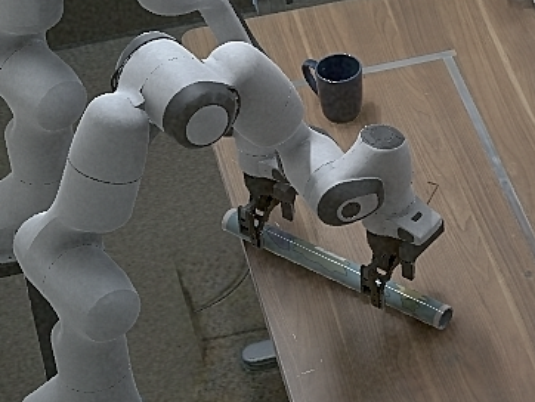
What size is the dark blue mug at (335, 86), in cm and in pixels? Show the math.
Actual span ~ 12.7 cm
Edges: (329, 54), (343, 123)
Apparent span = sqrt((343 - 329)**2 + (123 - 54)**2) = 70 px
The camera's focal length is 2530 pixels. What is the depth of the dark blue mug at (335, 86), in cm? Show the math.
Distance from the camera = focal length * actual span / apparent span = 2530 * 12.7 / 70 = 459.0 cm
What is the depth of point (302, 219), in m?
4.36
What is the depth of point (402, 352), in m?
4.11
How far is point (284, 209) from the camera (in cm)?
430.1
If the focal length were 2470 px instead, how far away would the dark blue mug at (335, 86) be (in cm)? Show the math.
Distance from the camera = focal length * actual span / apparent span = 2470 * 12.7 / 70 = 448.1 cm
